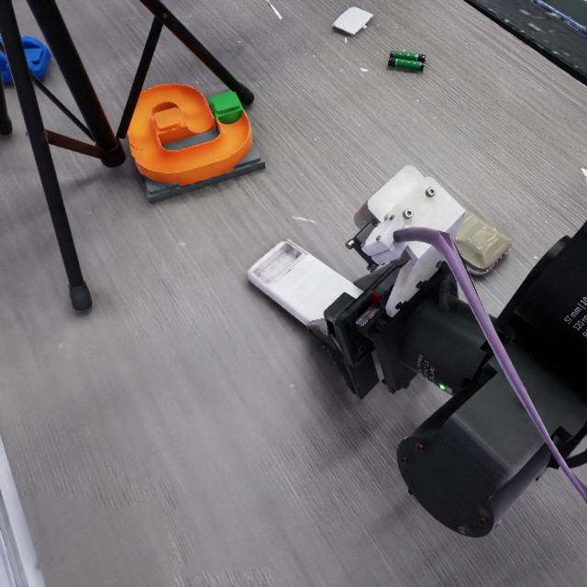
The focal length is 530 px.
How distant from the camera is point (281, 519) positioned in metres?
0.388

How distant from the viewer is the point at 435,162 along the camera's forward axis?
56.2cm

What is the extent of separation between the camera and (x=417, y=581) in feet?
1.191

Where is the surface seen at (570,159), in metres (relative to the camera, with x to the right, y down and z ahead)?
(0.289, -0.140, 0.554)

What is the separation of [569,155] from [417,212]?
35.6 centimetres

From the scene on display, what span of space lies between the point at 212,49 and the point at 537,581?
0.662 meters

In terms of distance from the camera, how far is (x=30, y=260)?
20.64 inches

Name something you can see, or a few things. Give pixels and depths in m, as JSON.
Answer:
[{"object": "green block", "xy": [229, 105], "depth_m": 0.575}, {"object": "white battery cover", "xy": [354, 21], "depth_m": 0.690}, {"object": "black stand", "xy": [44, 161], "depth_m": 0.416}, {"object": "grey plate", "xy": [252, 157], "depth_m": 0.560}]

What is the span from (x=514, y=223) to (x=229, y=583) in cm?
40.1

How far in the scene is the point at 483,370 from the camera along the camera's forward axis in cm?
26.9

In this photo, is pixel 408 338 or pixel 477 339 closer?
pixel 477 339

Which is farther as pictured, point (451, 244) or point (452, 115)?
point (452, 115)

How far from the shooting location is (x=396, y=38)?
67.7 cm

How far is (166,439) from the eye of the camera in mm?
424

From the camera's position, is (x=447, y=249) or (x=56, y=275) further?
(x=56, y=275)

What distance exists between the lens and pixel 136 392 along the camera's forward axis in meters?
0.446

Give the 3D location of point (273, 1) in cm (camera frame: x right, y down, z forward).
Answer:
(-2.7, -40.4, 73.5)

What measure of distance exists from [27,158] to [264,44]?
324 millimetres
